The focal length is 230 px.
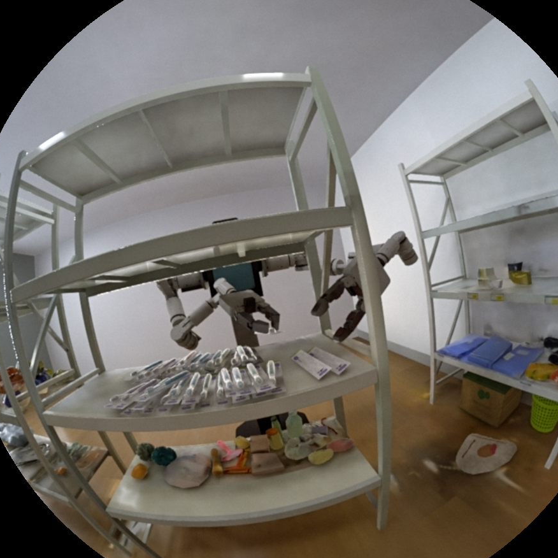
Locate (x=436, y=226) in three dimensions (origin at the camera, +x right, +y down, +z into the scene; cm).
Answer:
(141.1, -49.2, 170.5)

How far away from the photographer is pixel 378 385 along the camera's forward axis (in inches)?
20.84

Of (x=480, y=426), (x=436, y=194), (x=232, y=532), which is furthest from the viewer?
(x=436, y=194)

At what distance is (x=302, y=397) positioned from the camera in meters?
0.495

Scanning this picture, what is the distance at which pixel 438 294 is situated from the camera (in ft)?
4.251

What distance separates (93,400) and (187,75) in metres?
1.910

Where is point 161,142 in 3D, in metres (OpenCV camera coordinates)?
(-0.480, -0.545, 0.729)

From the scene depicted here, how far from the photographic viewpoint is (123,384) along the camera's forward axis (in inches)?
26.66

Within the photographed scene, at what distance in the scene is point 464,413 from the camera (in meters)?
1.106

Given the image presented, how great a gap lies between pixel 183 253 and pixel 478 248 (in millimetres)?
1916

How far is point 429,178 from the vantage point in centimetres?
163.0

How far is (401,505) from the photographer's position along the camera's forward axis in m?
0.632

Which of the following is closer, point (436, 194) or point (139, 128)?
point (139, 128)

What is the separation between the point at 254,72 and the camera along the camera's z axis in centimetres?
121.0

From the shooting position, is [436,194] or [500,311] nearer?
[500,311]

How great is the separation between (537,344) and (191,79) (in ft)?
9.799

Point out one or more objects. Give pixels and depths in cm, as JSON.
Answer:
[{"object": "pale pinkish-grey bag", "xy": [181, 472], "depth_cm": 67.8}, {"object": "white bag", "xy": [496, 451], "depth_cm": 60.0}]

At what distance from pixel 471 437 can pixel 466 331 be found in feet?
3.138
